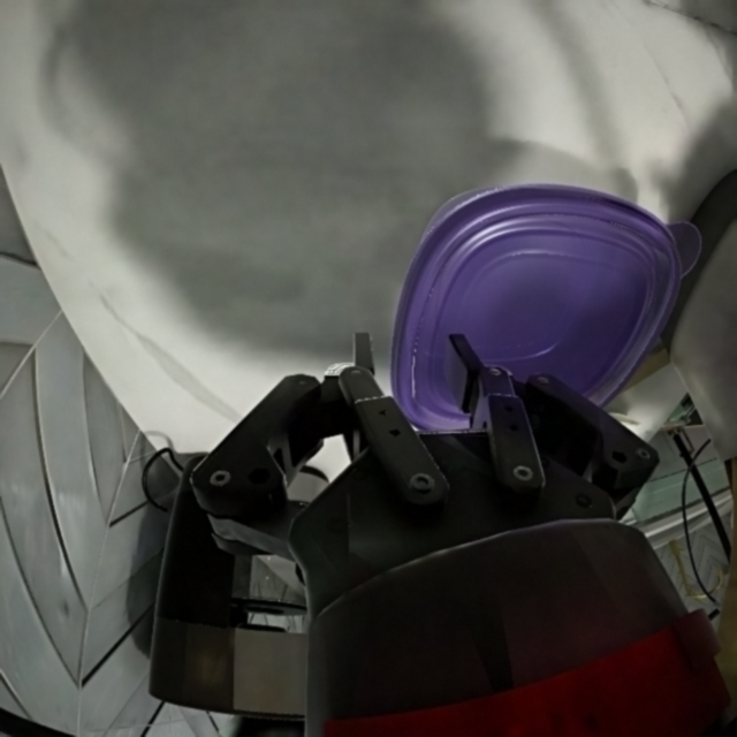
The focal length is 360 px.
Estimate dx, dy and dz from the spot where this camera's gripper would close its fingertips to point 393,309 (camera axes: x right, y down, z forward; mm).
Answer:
(-2, -30, 59)

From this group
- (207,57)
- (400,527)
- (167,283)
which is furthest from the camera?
(167,283)

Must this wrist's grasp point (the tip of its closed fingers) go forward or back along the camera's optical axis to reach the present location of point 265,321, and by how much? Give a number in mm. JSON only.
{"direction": "forward", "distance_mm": 60}

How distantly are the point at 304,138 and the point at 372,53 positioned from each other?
2.18 inches

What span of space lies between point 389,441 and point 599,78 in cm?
21.6

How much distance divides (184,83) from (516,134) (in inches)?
6.78

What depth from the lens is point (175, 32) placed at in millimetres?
102

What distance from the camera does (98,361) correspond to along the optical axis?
246 mm

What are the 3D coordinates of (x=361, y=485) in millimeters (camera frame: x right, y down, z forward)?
(-2, 28, 83)

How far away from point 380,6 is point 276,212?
0.123 metres

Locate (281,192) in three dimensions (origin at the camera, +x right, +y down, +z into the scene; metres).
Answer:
(-0.046, -0.093, 0.173)

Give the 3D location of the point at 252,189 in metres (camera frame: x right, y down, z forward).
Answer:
(-0.062, -0.095, 0.170)

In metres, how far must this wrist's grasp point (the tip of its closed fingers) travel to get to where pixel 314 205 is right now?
0.092

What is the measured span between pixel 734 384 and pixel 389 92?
0.869 feet

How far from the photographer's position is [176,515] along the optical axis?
0.971ft

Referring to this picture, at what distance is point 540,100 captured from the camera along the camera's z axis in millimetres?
137

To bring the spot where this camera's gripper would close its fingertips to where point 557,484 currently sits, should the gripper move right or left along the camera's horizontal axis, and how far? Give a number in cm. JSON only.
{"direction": "right", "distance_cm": 3.1}

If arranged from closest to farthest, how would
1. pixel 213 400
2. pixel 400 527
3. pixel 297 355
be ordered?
pixel 400 527, pixel 297 355, pixel 213 400

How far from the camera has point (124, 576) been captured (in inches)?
9.41

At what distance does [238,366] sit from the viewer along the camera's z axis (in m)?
0.260

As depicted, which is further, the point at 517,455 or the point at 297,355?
the point at 297,355

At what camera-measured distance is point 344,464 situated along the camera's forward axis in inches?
14.45

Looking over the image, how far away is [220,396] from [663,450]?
1.734 meters

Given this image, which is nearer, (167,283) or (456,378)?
(456,378)

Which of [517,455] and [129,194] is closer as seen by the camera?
[517,455]

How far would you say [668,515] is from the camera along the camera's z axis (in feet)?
3.298

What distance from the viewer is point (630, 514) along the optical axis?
40.21 inches
